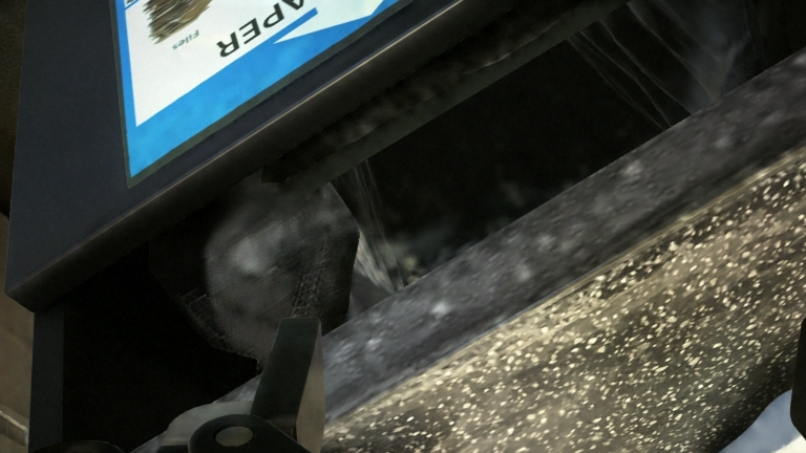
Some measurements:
* **measured fingertip distance to the spot at pixel column 492, row 0:** 25.5 cm
* **end effector lateral offset to the spot at pixel column 233, row 285:** left: 12.2 cm
* **gripper line to the spot at pixel column 725, row 437, vertical (wrist cam):** down: 10.7 cm
* **the spot at pixel column 725, row 437 ahead of fingertips along the gripper's pointing direction:** 13.9 cm
